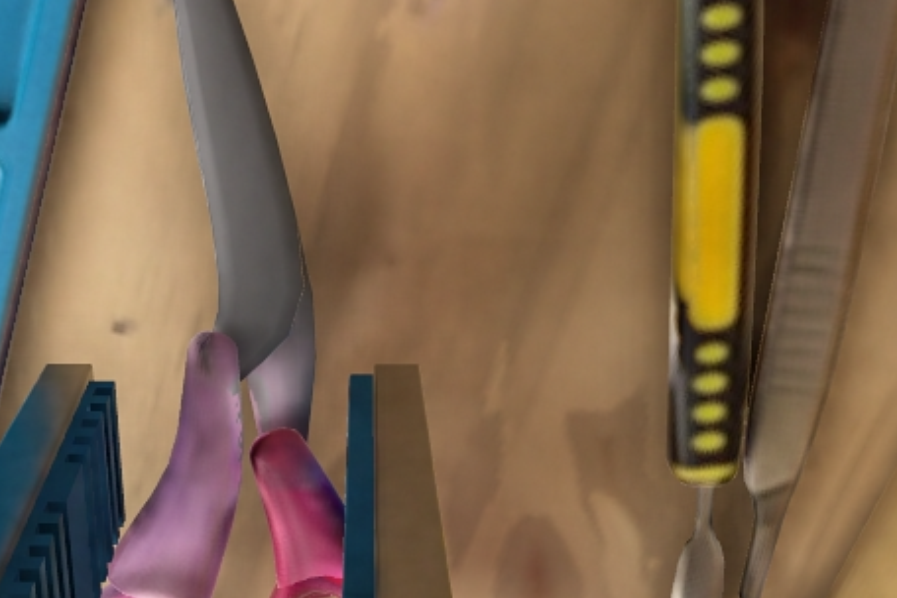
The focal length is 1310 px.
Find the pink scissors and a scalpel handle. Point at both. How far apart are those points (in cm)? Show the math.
Pink scissors: pixel (185, 549), depth ≈ 16.7 cm
Scalpel handle: pixel (807, 337), depth ≈ 18.4 cm
Gap across the image ≈ 8.9 cm
Depth gap = 18.4 - 16.7 = 1.7 cm
Total distance = sqrt(gap across the image^2 + depth gap^2) = sqrt(8.9^2 + 1.7^2) = 9.1 cm
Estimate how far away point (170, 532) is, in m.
0.166
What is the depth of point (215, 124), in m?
0.151
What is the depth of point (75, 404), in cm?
15.6
